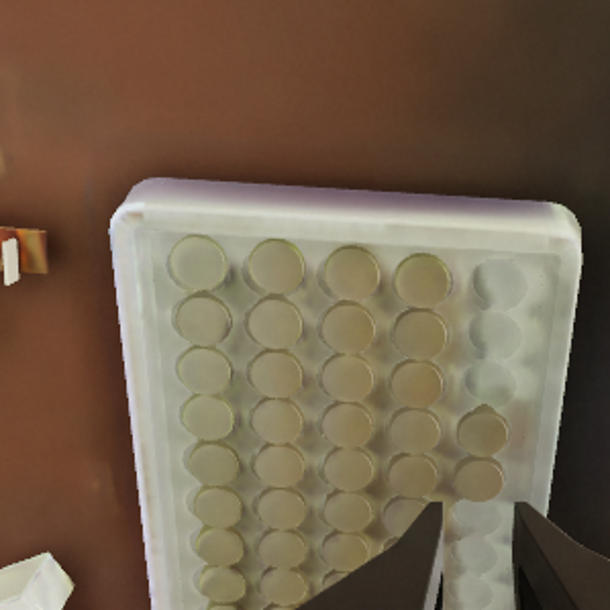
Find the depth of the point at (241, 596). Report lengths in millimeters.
211 millimeters from the camera.
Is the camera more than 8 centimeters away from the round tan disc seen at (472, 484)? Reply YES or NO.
YES
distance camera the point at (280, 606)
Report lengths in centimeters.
The point at (280, 606) sits about 20.8 centimeters away.
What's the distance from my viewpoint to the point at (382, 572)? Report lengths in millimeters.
Close to 128 millimeters.
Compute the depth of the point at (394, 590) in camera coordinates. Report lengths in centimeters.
Its depth is about 11.9 centimeters.
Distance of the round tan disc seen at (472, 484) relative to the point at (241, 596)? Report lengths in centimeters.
Estimated: 6.6 centimeters.
